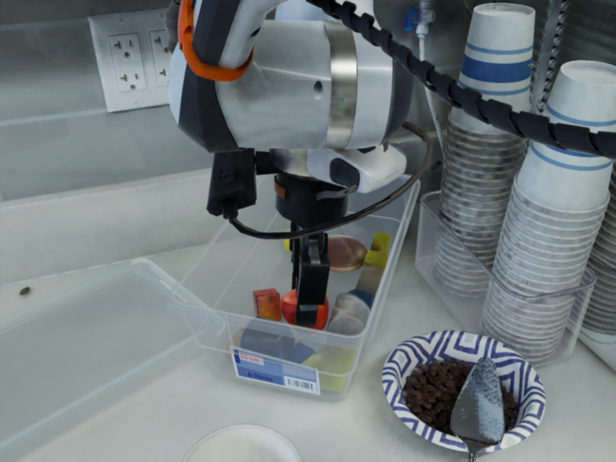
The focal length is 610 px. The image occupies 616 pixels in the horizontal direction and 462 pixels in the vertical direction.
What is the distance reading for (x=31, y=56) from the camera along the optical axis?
0.686 m

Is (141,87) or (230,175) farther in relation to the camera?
(141,87)

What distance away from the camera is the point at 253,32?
0.357m

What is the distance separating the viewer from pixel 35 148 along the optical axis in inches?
29.08

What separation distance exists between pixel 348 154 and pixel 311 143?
84mm

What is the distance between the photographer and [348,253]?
2.619ft

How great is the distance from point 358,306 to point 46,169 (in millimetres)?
417

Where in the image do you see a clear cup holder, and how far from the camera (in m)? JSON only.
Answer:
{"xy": [530, 323], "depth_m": 0.620}

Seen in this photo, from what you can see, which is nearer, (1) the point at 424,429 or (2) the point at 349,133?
(2) the point at 349,133

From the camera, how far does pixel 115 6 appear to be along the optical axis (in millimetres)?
691

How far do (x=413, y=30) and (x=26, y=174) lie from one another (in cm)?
53.5

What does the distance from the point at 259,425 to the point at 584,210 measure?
1.129ft

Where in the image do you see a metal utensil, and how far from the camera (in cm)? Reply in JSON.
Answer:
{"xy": [467, 420], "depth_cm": 55.3}

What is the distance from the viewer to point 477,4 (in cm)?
75.4

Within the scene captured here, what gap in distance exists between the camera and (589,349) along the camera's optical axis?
0.687 m

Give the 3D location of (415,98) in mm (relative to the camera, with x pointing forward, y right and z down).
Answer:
(892, 157, -192)

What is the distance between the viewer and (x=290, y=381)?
0.612 meters

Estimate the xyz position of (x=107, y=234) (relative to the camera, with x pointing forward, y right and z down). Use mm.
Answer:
(809, -263, 4)

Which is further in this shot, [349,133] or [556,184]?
[556,184]
